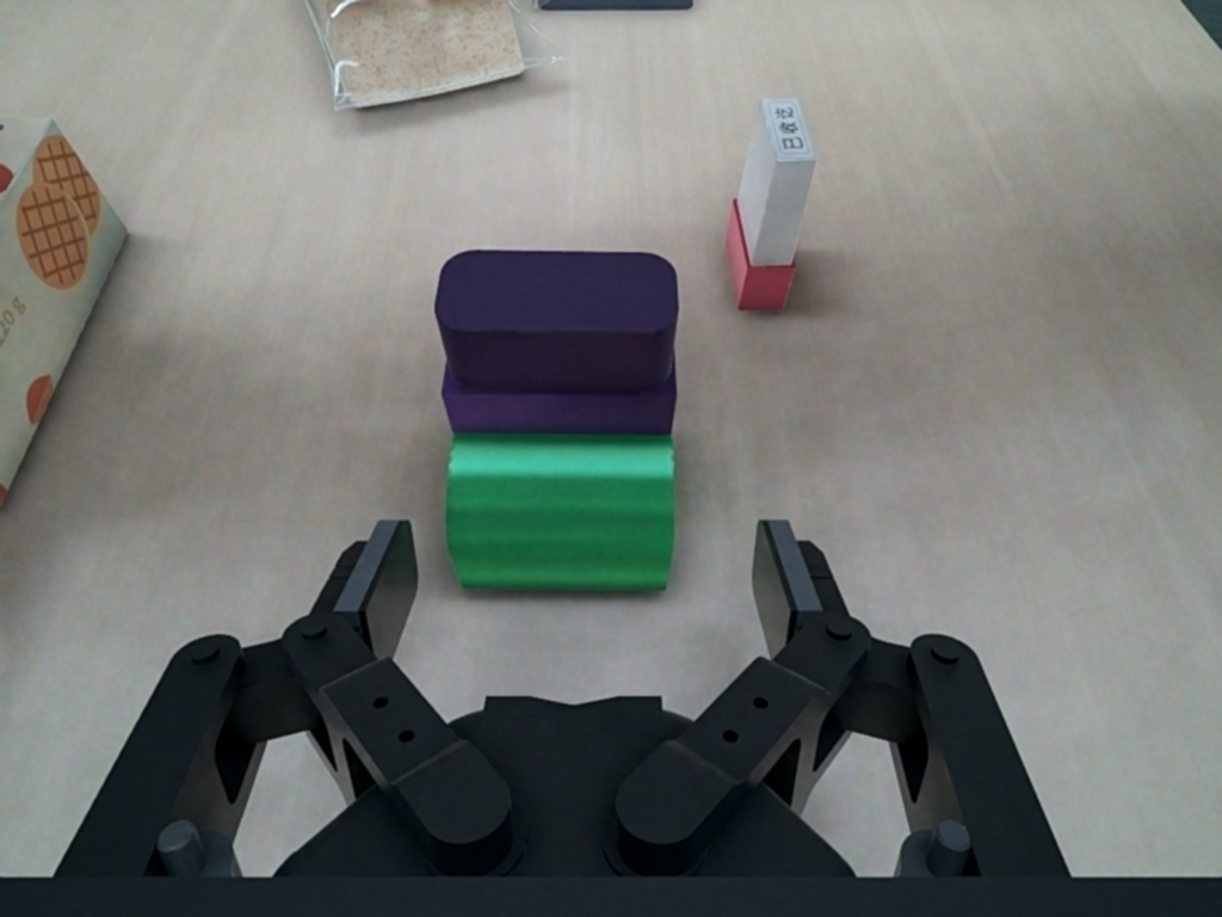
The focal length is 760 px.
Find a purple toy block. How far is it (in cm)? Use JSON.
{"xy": [506, 327], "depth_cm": 18.1}
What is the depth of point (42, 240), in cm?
25.9
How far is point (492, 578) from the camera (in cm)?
22.2
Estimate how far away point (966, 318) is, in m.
0.292
